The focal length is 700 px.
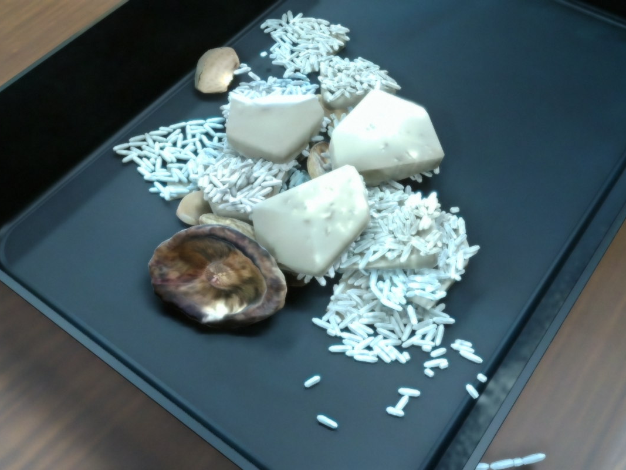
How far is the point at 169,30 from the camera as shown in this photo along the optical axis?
10.91 inches

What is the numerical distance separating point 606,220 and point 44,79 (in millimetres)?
190

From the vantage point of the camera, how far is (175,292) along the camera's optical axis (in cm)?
22.7

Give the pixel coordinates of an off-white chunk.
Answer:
[261,135]

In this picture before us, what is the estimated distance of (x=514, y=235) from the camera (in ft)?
0.81

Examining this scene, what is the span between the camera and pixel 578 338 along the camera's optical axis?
0.747ft

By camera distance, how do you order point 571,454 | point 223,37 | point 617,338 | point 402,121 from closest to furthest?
point 571,454
point 617,338
point 402,121
point 223,37

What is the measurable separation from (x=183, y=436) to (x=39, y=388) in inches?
1.93

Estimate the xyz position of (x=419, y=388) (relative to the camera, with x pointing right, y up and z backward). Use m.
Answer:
(0.033, -0.047, -0.215)

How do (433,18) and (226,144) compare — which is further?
(433,18)

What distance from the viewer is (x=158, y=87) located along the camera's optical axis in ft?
0.93

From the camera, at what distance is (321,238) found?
0.724 feet

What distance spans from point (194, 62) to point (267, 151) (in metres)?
0.07

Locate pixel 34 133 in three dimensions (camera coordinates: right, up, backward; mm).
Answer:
(-98, 36, -246)

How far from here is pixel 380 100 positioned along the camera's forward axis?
255 mm

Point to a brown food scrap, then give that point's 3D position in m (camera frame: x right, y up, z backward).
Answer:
(186, 265), at (-0.042, -0.010, -0.234)

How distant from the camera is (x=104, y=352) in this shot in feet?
0.58

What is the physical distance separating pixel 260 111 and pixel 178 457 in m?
0.12

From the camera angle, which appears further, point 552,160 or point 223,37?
point 223,37
